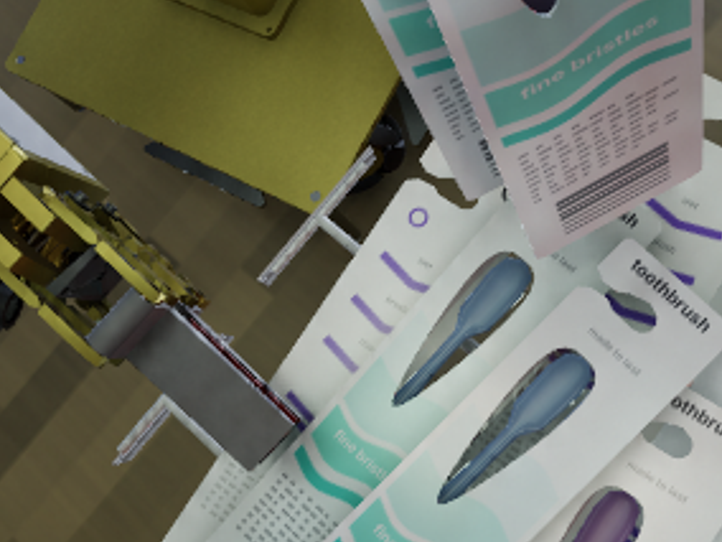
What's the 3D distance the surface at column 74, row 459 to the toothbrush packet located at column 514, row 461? 1253 mm
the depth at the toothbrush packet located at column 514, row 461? 396 mm
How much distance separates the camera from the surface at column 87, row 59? 1382 mm
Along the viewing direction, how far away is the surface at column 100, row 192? 444 mm
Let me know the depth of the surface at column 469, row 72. 221 mm
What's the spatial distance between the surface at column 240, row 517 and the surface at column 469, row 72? 255 mm
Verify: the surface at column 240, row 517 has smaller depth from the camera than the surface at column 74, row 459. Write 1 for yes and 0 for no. 1
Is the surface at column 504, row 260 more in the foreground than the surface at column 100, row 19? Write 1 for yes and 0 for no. 1
